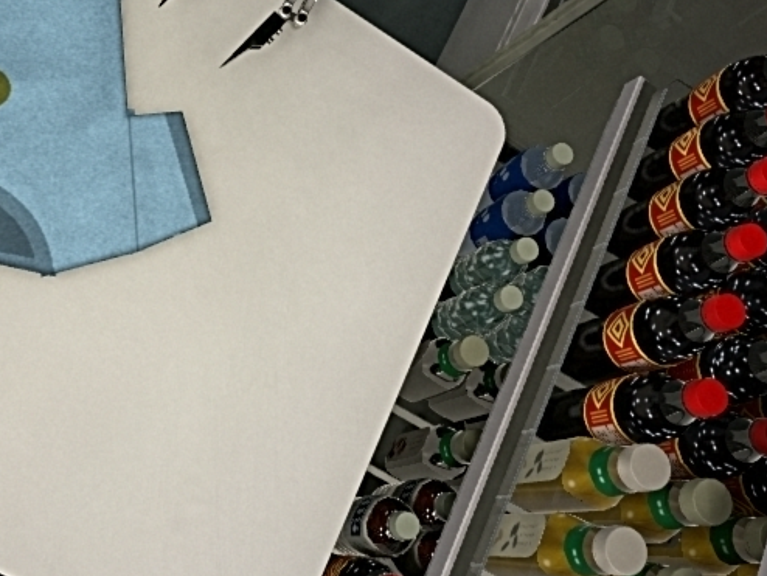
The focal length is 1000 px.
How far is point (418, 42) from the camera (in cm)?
187.8
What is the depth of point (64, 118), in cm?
82.6
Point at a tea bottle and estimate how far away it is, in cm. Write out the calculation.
Pixel: (607, 472)
Endpoints: (590, 437), (590, 510)
Apparent size = 510 − 437 = 73 px
True size ≈ 6.5 cm
Distance = focal length × true size / apparent size = 1000 × 6.5 / 73 = 89.0 cm
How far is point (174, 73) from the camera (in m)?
0.872
